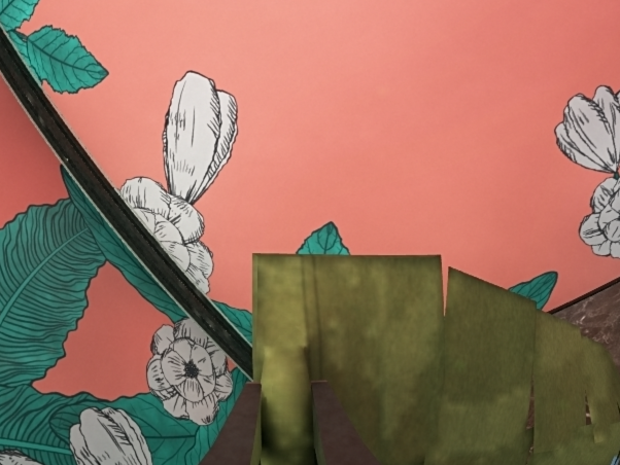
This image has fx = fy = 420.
The camera is separated from the surface at [207, 96] by 505 mm.
The camera's distance to the surface at [586, 128] comes out to 413 mm.
The estimated depth of the surface at [286, 340] from the camera is 105 mm.
The distance separating the surface at [441, 404] and the surface at [286, 340] is roughly 77 mm.
In this image, the depth of the surface at [229, 50] is roughly 467 mm.
From the look of it, the surface at [441, 404] is 143 mm from the camera.
The surface at [271, 128] sits 509 mm from the camera.
The 3D distance between the surface at [586, 128] and the surface at [271, 128] comes to 396 mm.
